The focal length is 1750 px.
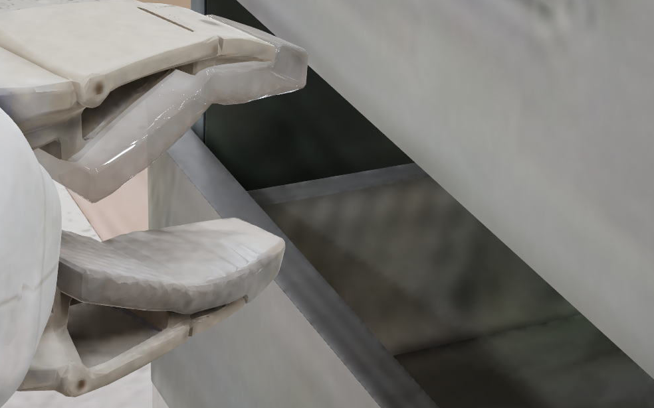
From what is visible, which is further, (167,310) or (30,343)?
(167,310)

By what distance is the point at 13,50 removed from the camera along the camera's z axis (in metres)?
0.412

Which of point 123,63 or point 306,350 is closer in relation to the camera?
point 123,63

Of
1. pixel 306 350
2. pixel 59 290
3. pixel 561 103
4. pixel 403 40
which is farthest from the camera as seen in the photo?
pixel 306 350

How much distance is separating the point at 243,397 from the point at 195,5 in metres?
0.179

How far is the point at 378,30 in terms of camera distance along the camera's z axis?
1.857 ft

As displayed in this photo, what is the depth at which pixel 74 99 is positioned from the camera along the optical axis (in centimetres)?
39.9

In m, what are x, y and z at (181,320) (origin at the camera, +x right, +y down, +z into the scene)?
(-0.039, 0.031, 0.464)

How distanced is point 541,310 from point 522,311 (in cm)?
1.2

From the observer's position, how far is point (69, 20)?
428mm

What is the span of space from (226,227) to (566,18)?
113mm

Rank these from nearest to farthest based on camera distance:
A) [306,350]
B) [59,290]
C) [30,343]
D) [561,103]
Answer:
[30,343]
[59,290]
[561,103]
[306,350]

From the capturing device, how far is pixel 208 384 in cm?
78.8

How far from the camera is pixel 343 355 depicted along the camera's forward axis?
0.642 m

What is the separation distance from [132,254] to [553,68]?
0.124 metres

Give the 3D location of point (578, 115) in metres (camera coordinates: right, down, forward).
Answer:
(0.066, -0.023, 0.462)

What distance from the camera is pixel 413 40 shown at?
1.784 ft

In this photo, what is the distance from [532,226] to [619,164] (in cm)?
5.2

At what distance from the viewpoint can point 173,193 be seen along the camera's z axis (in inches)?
31.11

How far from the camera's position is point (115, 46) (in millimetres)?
415

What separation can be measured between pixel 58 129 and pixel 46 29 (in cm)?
2.8

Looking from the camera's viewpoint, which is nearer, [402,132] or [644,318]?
[644,318]

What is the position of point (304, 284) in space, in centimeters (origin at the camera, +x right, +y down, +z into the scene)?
(-0.9, 3.2, 68.8)
